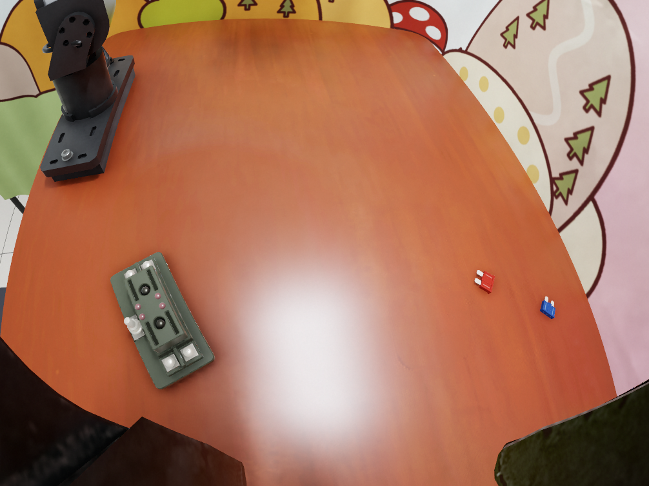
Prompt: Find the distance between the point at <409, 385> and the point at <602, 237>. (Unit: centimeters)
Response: 27.3 centimeters

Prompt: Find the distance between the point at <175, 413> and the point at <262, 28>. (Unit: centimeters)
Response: 54.1 centimeters

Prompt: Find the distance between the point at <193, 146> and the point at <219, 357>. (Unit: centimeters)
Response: 20.8 centimeters

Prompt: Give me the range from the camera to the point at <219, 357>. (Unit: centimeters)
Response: 21.6 centimeters

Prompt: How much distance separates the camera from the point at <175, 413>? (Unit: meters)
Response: 0.190 meters

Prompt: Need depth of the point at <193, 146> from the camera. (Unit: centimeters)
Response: 30.5 centimeters

